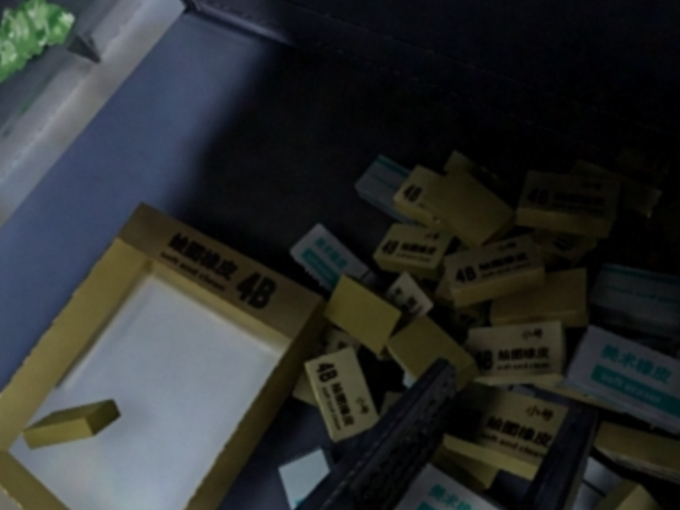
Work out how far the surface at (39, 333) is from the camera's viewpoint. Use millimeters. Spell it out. two hundred ninety-four millimetres
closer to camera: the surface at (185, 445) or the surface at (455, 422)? the surface at (455, 422)
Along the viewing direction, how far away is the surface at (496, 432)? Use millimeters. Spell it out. one hundred twenty-eight millimetres
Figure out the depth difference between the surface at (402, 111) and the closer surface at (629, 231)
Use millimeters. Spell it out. seventy-six millimetres
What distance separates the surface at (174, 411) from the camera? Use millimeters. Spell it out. two hundred thirty-nine millimetres
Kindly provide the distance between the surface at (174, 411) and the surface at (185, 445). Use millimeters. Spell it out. nineteen millimetres
